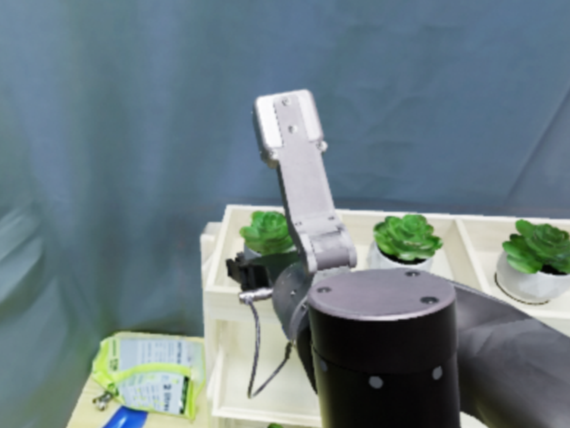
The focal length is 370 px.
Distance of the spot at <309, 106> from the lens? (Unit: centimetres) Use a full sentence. By my estimate, the spot at <309, 106> is 25.9cm from the camera.
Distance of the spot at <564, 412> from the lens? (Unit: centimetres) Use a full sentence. By my estimate, the spot at <564, 412> is 16.6cm from the camera.
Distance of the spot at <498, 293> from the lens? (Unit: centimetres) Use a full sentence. By my estimate, the spot at <498, 293> is 41.8cm from the camera.
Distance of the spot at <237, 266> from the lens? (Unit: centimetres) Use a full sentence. By my estimate, the spot at <237, 266> is 34.6cm from the camera.
